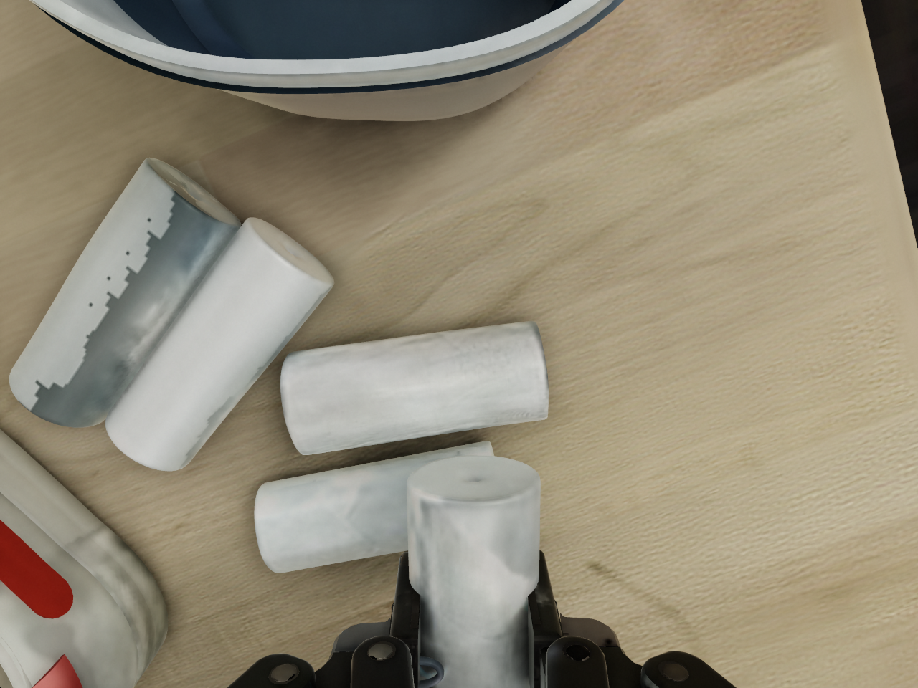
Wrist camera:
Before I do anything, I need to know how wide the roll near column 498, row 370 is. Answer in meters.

0.03

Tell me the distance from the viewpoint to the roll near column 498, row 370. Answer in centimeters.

20

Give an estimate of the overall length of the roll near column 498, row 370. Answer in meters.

0.08

